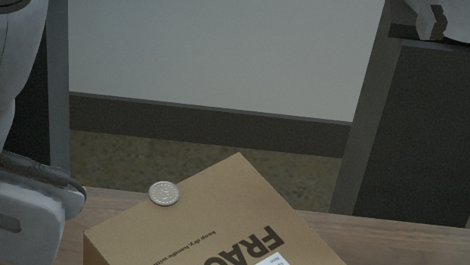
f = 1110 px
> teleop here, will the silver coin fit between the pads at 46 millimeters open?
Yes.
